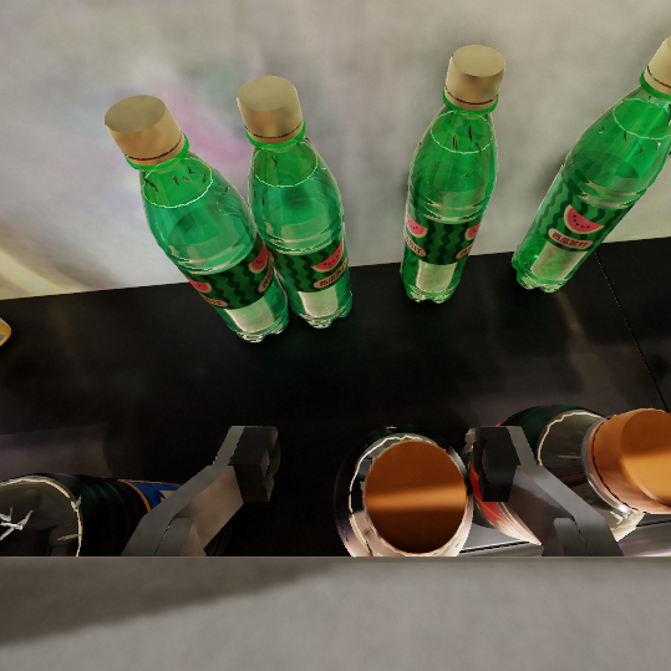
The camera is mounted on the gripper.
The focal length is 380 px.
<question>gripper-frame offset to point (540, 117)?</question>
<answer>right by 117mm, up by 91mm, forward by 213mm</answer>
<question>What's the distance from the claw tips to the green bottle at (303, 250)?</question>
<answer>160mm</answer>
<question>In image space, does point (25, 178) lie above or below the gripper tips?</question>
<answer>above</answer>
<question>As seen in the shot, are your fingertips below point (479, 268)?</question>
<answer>yes</answer>
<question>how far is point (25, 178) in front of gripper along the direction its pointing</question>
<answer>185mm</answer>
